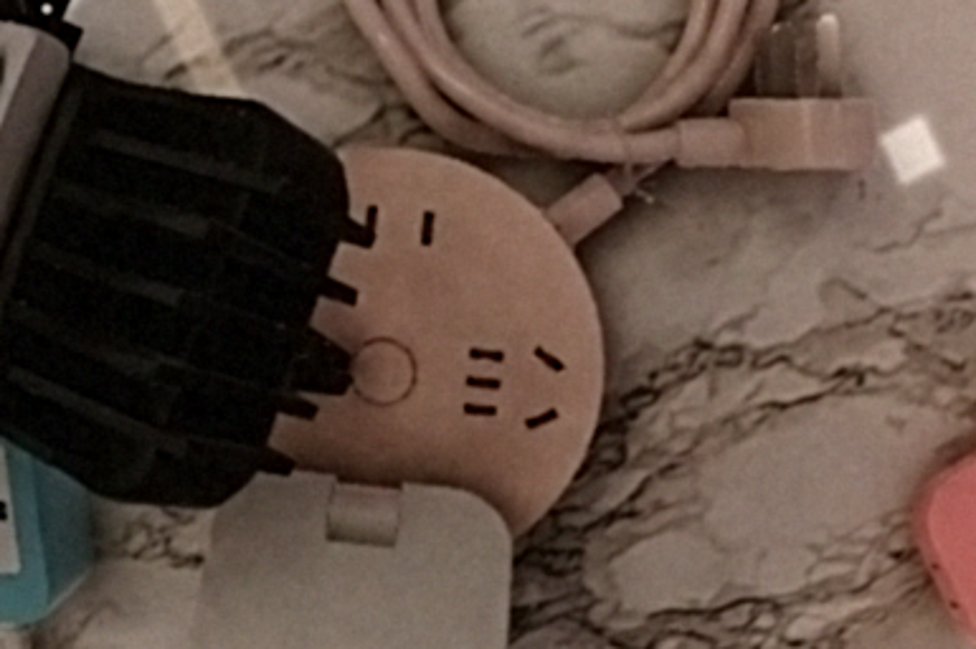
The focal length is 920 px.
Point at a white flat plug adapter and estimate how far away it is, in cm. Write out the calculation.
Position in the image: (287, 627)
Opposite edges: (197, 592), (506, 627)
Apparent size = sqrt((506 - 197)^2 + (627 - 592)^2) = 311 px
True size: about 6.5 cm
Depth = focal length * true size / apparent size = 920 * 6.5 / 311 = 19.2 cm
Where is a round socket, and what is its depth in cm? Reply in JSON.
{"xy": [434, 313], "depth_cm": 20.5}
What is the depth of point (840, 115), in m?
0.19
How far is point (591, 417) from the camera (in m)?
0.21
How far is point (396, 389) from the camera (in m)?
0.21
